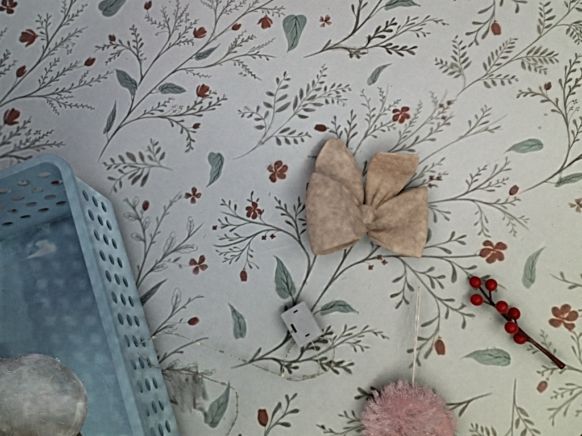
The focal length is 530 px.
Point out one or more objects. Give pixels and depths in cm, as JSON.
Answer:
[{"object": "red berry sprig", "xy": [523, 336], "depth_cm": 35.8}, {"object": "beige fabric bow", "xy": [403, 229], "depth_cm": 36.9}, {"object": "pink pompom ball", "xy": [402, 414], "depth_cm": 32.7}]

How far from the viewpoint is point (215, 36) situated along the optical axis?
0.444 metres

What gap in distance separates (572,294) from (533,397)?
0.075m

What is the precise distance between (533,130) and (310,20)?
0.196 meters

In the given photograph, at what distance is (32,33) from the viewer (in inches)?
18.33

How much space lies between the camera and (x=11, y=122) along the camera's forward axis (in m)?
0.448

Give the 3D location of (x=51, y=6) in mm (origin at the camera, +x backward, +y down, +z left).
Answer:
(-469, -187, 211)

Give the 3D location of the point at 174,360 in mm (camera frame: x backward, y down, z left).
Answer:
(-389, 104, 85)

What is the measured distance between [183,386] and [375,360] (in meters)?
0.139

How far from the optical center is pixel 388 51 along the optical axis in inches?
16.68

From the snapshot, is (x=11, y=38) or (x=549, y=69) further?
(x=11, y=38)

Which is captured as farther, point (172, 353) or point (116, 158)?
point (116, 158)

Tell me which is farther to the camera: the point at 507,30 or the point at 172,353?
the point at 507,30

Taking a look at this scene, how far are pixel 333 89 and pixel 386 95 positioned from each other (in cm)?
4.2

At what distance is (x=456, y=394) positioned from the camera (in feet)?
1.190

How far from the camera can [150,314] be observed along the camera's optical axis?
0.399m

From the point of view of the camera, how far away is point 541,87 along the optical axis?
403 millimetres

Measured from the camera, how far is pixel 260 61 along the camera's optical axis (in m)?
0.435
